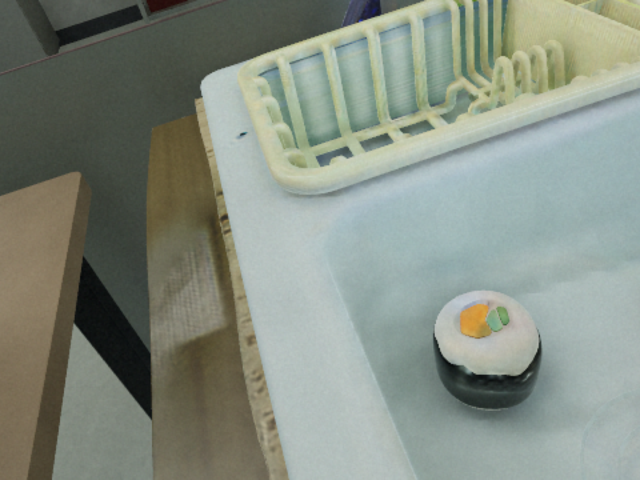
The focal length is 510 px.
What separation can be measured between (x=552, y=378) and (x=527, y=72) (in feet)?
0.471

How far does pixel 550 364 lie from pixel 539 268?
4.6 cm

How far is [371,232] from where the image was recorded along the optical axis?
0.644 ft

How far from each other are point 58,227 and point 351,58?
274mm

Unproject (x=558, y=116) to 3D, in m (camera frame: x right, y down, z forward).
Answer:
(0.088, -0.046, 0.199)

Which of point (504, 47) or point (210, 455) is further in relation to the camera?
point (504, 47)

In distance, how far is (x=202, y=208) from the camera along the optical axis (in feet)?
1.202

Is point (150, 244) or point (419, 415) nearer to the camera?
point (419, 415)

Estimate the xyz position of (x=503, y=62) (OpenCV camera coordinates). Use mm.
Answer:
(86, -84, 249)

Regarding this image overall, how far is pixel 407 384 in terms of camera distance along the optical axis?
193 millimetres

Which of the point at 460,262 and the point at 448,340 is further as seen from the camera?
the point at 460,262

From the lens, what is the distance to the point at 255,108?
237 millimetres

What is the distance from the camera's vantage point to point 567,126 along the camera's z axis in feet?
0.643

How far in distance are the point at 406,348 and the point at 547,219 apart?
78 mm

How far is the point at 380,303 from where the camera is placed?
0.216 m

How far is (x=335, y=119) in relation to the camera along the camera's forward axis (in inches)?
12.25

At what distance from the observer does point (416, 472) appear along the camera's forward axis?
16.5cm

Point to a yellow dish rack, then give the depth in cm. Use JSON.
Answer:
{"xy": [567, 42], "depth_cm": 25.5}
